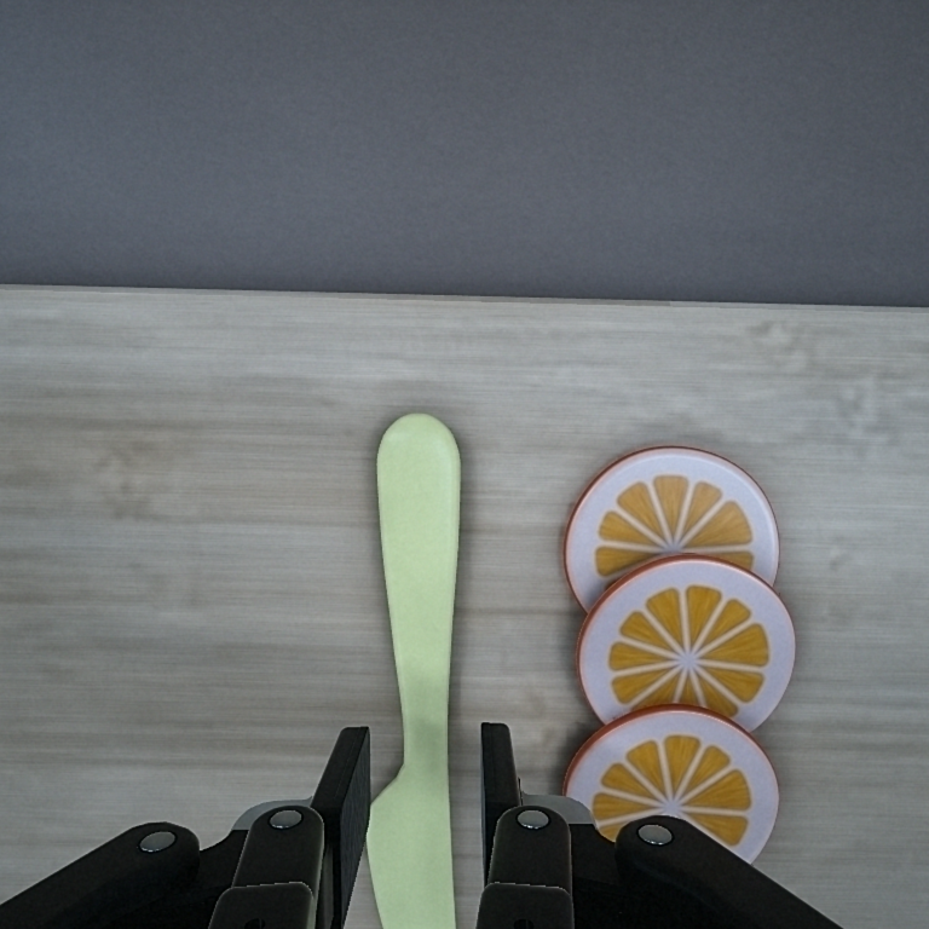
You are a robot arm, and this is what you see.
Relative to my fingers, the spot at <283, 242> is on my left.
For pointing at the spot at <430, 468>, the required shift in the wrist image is up.
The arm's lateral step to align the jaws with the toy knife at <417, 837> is 0.4 cm to the left.
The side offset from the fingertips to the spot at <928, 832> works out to 13.5 cm to the right.
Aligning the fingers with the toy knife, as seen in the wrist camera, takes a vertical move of 3.2 cm down.
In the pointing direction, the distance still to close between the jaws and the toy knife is 2.7 cm.
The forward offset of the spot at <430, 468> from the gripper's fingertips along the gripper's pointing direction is 2.2 cm.
